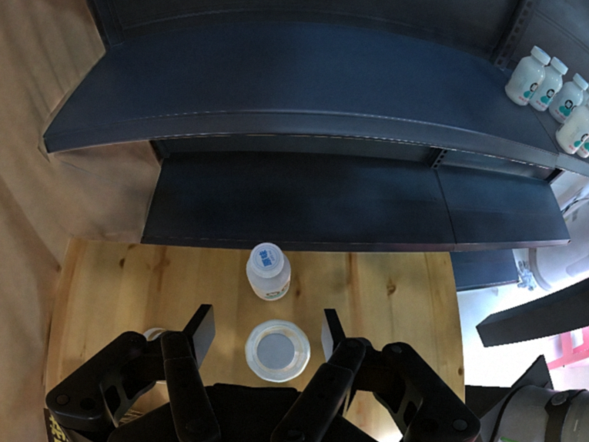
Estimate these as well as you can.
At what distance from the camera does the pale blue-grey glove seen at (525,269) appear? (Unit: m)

Its depth is about 1.220 m.

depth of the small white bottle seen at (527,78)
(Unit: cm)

It's roughly 31.6 cm from the lens.

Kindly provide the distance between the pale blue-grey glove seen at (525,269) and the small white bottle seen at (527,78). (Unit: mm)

I'd say 1455 mm.

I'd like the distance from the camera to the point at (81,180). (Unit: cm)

It's roughly 41.1 cm from the lens.

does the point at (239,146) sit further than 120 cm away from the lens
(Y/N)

N

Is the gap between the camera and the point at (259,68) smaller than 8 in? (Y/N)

N

